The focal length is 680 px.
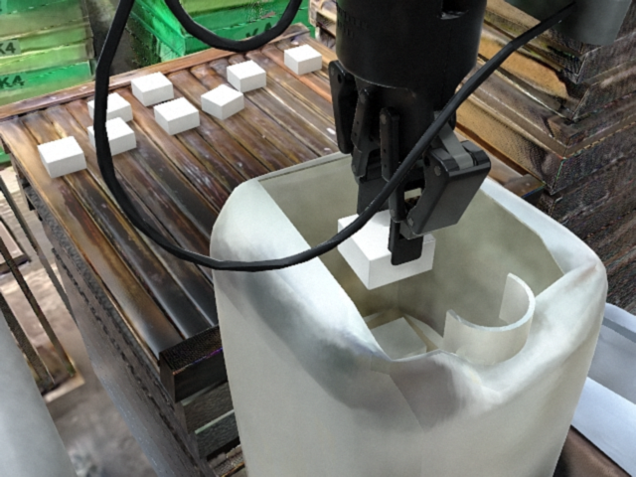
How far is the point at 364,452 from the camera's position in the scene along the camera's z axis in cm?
45.0

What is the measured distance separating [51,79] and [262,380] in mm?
1586

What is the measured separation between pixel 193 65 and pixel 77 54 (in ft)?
2.875

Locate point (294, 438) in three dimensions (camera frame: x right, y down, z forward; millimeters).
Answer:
(-18, 153, 524)

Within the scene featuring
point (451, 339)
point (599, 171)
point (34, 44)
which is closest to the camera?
point (451, 339)

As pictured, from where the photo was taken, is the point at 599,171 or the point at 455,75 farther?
the point at 599,171

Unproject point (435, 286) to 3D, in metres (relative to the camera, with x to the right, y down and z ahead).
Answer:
(0.126, 0.052, 0.732)

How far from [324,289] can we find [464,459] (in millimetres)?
150

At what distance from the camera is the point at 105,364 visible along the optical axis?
1201 mm

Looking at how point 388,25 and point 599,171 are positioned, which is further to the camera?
point 599,171

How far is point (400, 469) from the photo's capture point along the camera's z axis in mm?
450

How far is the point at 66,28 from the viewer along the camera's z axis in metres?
1.808

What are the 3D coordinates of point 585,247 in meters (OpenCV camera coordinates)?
(0.194, 0.007, 0.496)

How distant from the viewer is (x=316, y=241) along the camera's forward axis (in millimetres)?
681

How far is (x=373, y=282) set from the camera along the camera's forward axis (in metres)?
0.429

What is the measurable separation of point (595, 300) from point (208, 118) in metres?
0.702

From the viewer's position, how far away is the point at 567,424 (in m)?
0.552

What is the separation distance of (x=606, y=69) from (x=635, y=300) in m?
0.708

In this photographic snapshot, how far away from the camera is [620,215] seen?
1124mm

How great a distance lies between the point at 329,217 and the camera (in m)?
0.670

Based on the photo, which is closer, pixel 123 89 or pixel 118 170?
pixel 118 170

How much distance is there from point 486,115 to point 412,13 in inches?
28.16

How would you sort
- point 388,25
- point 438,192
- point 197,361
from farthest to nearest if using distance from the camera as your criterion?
point 197,361, point 438,192, point 388,25
